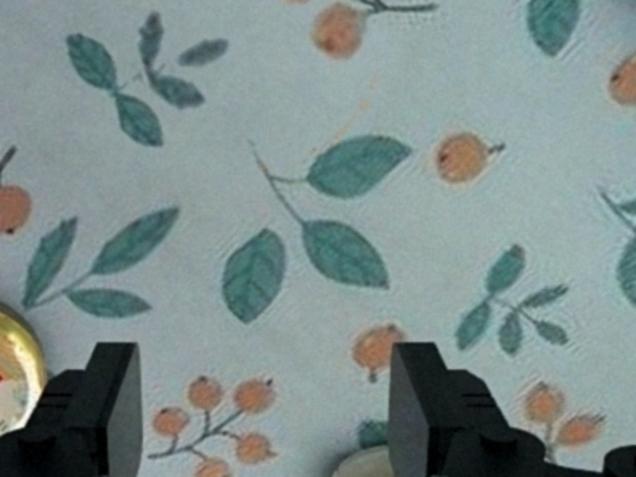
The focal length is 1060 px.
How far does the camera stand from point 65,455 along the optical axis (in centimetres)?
13.2

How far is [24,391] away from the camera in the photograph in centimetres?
45.9

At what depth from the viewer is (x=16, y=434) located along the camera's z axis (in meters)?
0.138

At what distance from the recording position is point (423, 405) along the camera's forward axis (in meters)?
0.153

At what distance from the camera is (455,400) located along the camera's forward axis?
155 millimetres

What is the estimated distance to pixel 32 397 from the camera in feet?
1.512

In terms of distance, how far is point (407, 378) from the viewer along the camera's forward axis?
16.5cm

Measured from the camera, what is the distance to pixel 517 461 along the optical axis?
13.4 cm
